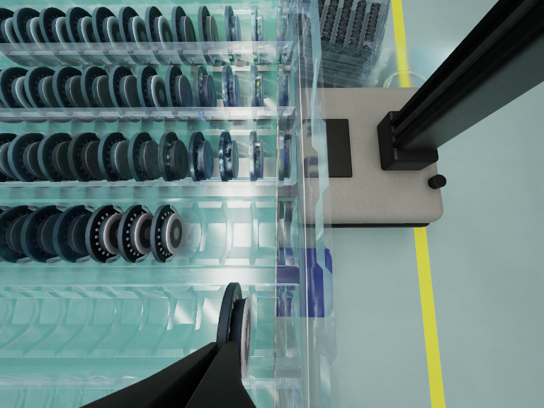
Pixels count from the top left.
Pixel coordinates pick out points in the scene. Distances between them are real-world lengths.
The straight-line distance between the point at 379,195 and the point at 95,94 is 0.715 m.
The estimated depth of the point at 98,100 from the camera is 0.173 m.
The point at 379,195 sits 0.717 m from the camera.
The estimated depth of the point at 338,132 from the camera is 0.752 m.
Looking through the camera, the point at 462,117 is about 0.488 m away.
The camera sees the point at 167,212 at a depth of 0.160 m.
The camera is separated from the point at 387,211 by 0.709 m.
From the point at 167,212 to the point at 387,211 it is 0.693 m.
